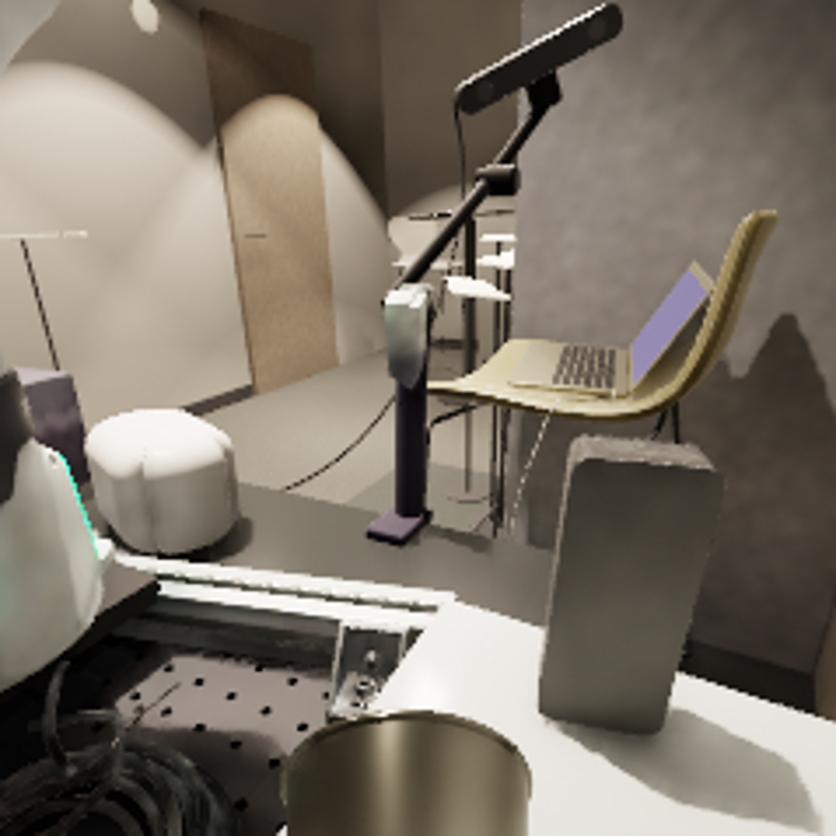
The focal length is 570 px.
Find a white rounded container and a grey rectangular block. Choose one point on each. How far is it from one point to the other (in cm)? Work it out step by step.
White rounded container: pixel (180, 505), depth ≈ 47.2 cm
Grey rectangular block: pixel (610, 501), depth ≈ 21.1 cm
Offset in the image plane ≈ 25.6 cm
Depth offset = 47.2 − 21.1 = 26.1 cm
Distance = √(offset in the image plane² + depth offset²) = √(25.6² + 26.1²) = 36.6 cm
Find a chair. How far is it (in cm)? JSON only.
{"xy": [729, 288], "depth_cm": 75.3}
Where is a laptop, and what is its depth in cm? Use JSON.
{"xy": [554, 358], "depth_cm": 116.7}
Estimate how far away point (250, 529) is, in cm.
54.2
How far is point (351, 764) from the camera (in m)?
0.139
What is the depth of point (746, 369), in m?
1.167
